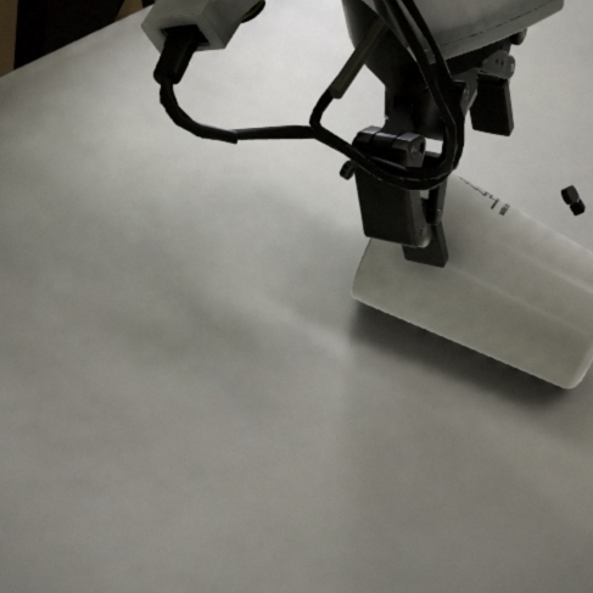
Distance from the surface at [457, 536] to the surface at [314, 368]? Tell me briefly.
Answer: Roughly 12.1 centimeters in a straight line.
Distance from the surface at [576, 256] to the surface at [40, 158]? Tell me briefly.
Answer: Roughly 31.2 centimeters in a straight line.
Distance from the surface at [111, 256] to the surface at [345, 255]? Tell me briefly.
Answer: Roughly 13.2 centimeters in a straight line.
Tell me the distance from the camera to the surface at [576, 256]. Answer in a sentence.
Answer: The depth is 79.4 centimeters.
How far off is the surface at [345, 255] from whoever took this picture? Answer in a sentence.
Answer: That's 87.4 centimeters.
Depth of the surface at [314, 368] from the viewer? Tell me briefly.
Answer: Approximately 80.6 centimeters.
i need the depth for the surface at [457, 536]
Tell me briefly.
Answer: 74.1 centimeters from the camera.
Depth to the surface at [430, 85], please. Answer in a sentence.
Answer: I'd estimate 58.4 centimeters.
